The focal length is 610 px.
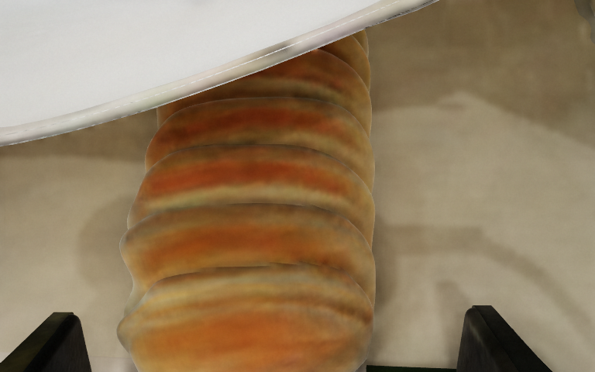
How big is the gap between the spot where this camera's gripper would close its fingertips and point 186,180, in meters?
0.04

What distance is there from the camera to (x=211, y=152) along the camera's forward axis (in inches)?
5.74

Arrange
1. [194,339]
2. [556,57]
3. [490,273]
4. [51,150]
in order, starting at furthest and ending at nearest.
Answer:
[556,57], [51,150], [490,273], [194,339]

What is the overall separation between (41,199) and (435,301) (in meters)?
0.13

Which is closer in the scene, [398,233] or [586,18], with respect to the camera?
[398,233]

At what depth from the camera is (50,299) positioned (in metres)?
0.17

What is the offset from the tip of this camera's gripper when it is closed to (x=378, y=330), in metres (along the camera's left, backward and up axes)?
(-0.027, -0.021, -0.003)

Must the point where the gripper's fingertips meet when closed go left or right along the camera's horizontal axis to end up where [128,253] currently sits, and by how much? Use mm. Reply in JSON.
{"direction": "left", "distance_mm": 33}

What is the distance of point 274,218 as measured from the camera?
0.13 meters

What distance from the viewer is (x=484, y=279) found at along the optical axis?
0.17 m

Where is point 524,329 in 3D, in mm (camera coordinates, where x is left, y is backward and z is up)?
(-60, -160, -38)

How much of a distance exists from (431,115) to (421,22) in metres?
0.06

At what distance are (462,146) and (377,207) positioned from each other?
41 millimetres

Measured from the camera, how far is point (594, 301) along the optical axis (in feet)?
0.55

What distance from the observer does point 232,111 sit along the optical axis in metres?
0.15

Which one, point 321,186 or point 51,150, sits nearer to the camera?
point 321,186

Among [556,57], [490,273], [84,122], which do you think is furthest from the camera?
[556,57]

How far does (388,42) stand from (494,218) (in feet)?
0.31

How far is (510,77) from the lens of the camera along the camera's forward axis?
0.23 meters

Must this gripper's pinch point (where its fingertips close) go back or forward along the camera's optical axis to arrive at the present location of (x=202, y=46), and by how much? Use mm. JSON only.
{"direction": "back", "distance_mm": 86}

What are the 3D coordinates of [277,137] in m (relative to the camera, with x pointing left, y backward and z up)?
(0.005, -0.151, 0.012)

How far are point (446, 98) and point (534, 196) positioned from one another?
0.169 feet

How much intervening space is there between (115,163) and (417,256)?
10.5 centimetres

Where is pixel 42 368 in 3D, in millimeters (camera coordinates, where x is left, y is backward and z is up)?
(49, -117, -35)

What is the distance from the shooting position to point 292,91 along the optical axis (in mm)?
163

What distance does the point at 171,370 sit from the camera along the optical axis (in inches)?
5.03

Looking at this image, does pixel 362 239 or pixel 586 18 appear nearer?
pixel 362 239
